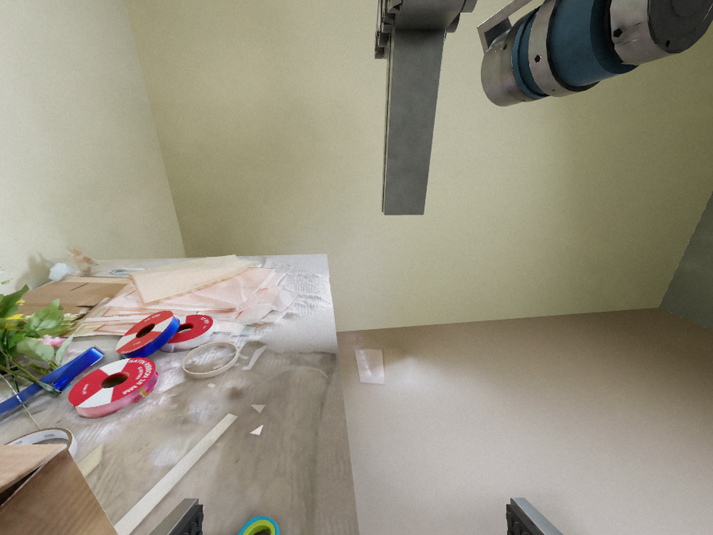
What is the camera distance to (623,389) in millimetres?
1380

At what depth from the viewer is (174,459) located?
0.280m

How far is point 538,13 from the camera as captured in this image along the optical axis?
0.759ft

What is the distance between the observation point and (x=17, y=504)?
8.3 centimetres

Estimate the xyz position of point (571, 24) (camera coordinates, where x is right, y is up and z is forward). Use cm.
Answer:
(14.9, 16.8, 21.0)

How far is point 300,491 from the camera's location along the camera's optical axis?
0.833 ft

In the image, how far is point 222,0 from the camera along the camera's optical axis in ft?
3.926

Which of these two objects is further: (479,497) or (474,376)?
(474,376)

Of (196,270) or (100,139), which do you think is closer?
(196,270)

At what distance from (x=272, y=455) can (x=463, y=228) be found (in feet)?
5.400

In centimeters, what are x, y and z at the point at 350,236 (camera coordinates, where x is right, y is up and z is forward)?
(-3.5, 17.1, 162.0)

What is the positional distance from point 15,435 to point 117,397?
0.104 meters

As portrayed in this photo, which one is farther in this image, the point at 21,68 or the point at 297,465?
the point at 21,68

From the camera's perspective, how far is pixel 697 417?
1230 mm

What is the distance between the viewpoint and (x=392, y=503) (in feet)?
2.914

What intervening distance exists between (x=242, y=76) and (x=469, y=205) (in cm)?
131.7

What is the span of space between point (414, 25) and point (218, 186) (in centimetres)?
152.0
